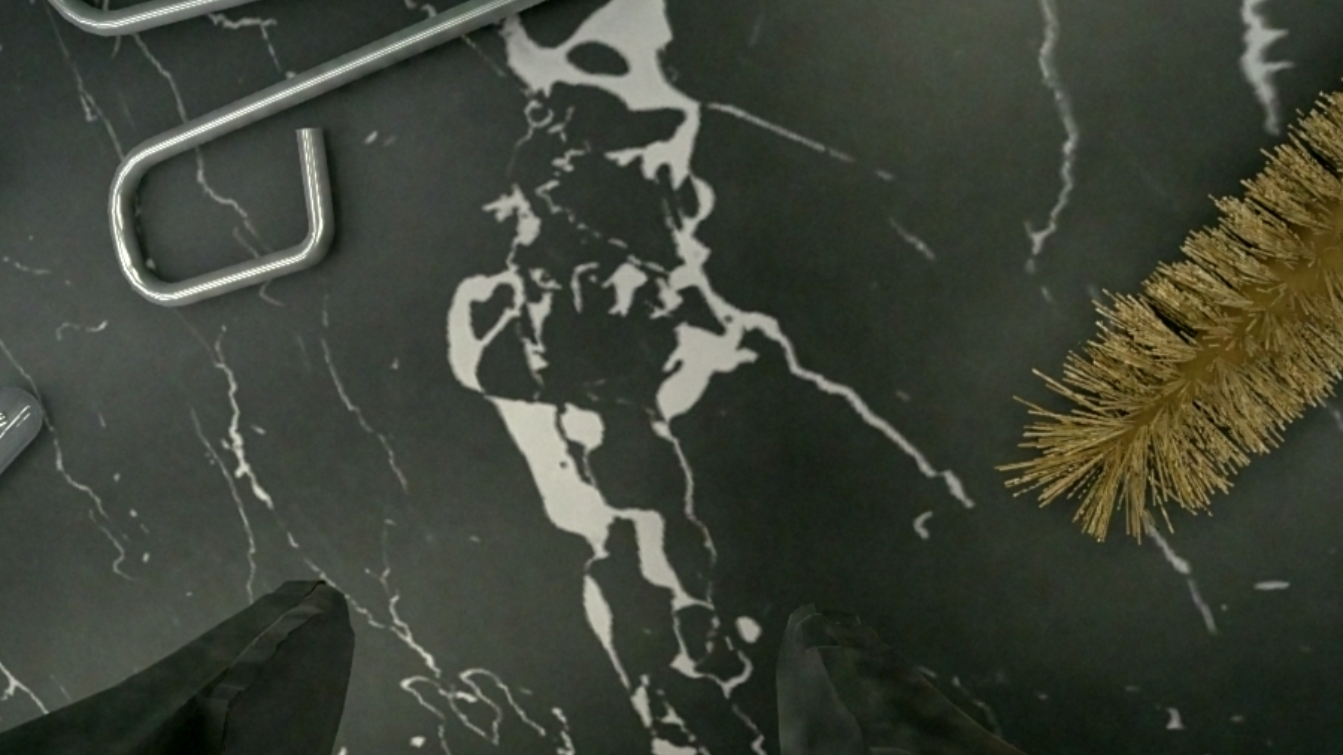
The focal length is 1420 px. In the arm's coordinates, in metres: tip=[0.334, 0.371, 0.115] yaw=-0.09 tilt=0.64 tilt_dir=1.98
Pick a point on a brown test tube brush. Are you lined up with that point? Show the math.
Brown test tube brush: pixel (1246, 321)
Going straight down, the gripper lands at: (801, 367)
Offset right in the image ≈ 0.061 m
Offset up in the image ≈ 0.018 m
Image right, in the arm's axes = (cos(yaw), sin(yaw)) = (cos(-0.09), sin(-0.09)) = (0.996, -0.090)
Image up, in the arm's axes = (-sin(yaw), cos(yaw)) = (0.090, 0.996)
Move = offset right × image right + offset up × image up = 0.061 × (0.996, -0.090) + 0.018 × (0.090, 0.996) = (0.062, 0.012) m
Goal = tip + move = (0.334, 0.371) + (0.062, 0.012) = (0.396, 0.383) m
Distance to move = √(0.062² + 0.012²) = 0.063 m
Lined up (within 0.02 m)? 0.063 ≥ 0.02, so no
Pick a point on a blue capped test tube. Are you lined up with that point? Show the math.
Blue capped test tube: pixel (11, 409)
Going straight down, the gripper lands at: (801, 367)
Offset right in the image ≈ -0.151 m
Offset up in the image ≈ -0.028 m
Image right, in the arm's axes = (cos(yaw), sin(yaw)) = (cos(-0.09), sin(-0.09)) = (0.996, -0.090)
Image up, in the arm's axes = (-sin(yaw), cos(yaw)) = (0.090, 0.996)
Move = offset right × image right + offset up × image up = -0.151 × (0.996, -0.090) + (-0.028) × (0.090, 0.996) = (-0.153, -0.014) m
Goal = tip + move = (0.334, 0.371) + (-0.153, -0.014) = (0.181, 0.357) m
Distance to move = √((-0.153)² + (-0.014)²) = 0.154 m
Lined up (within 0.02 m)? 0.154 ≥ 0.02, so no
